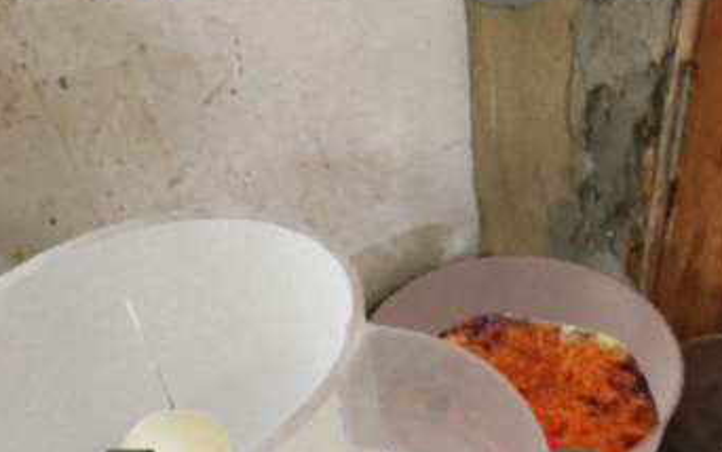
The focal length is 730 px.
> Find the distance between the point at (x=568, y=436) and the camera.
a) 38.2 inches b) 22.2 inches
b
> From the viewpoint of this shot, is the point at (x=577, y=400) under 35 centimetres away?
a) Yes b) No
b
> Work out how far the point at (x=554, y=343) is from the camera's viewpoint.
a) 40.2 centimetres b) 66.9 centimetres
b
